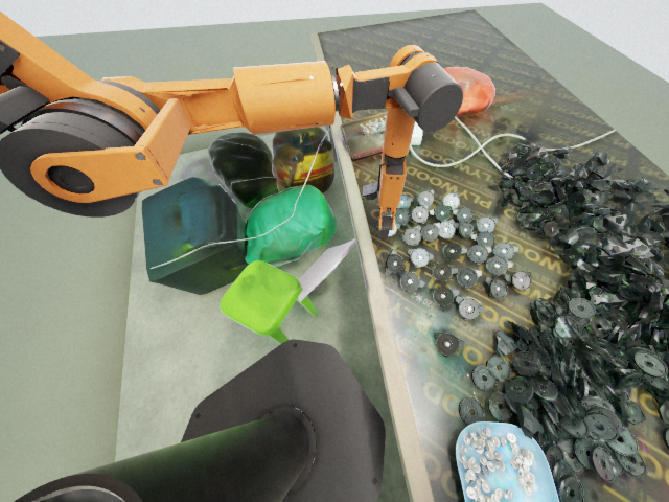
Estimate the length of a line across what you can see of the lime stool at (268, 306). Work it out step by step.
Real span ≈ 22.3 cm
Edge pixels: (254, 332), (287, 273)
Span in the image = √((287 − 254)² + (332 − 273)²) = 68 px
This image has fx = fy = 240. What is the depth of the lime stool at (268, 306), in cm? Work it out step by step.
Depth = focal length × real span / span in the image = 240 × 22.3 / 68 = 78.7 cm
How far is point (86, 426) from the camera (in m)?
1.001
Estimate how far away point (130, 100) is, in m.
0.184
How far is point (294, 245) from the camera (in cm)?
117.4
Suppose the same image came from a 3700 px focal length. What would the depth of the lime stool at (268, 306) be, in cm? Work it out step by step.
Depth = focal length × real span / span in the image = 3700 × 22.3 / 68 = 1213.4 cm
